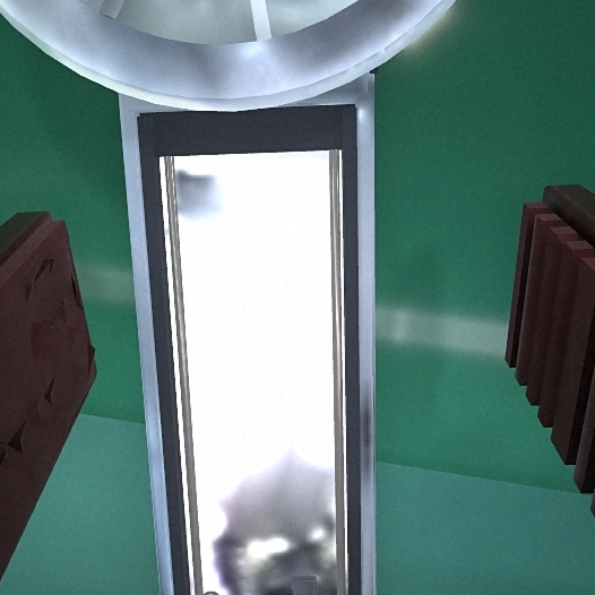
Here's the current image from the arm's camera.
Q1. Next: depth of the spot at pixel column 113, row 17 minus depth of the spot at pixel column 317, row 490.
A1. around -2.6 cm

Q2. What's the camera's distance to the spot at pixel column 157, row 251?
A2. around 7.9 cm

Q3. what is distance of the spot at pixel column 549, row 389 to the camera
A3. around 6.8 cm

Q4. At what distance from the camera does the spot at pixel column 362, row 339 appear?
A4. around 8.1 cm

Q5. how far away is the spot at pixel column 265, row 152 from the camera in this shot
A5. around 7.8 cm

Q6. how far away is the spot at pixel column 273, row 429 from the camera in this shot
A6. around 8.7 cm

